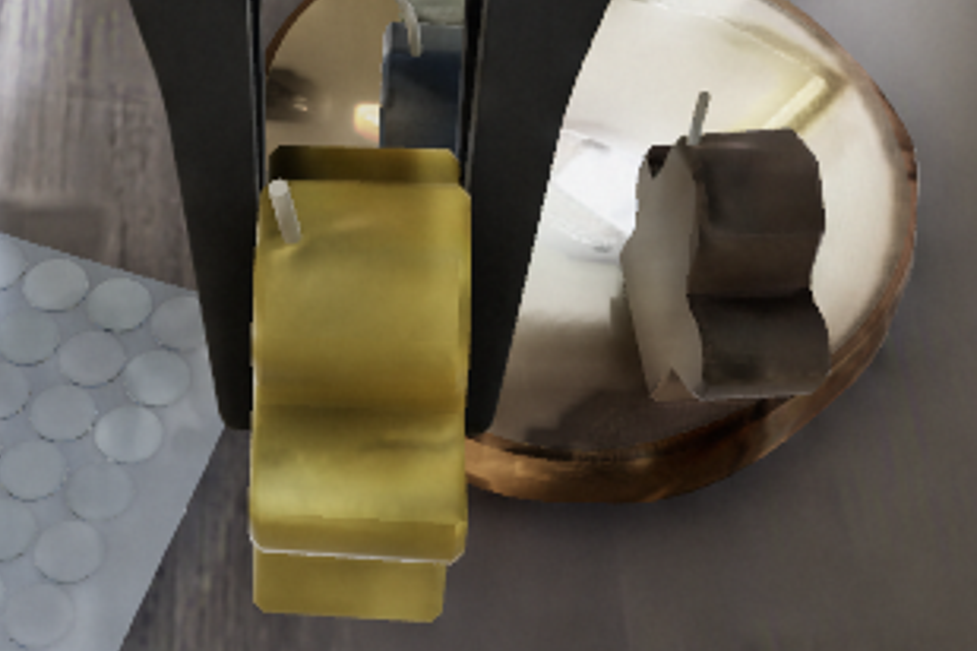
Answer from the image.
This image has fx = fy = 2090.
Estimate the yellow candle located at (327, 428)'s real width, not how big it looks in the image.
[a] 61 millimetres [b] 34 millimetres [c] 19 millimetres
[c]
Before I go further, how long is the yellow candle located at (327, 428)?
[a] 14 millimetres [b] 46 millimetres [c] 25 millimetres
[b]
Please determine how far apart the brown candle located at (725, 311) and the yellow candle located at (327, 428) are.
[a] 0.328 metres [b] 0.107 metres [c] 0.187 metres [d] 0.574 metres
[b]
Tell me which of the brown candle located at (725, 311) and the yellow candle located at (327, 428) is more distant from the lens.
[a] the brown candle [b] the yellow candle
[a]
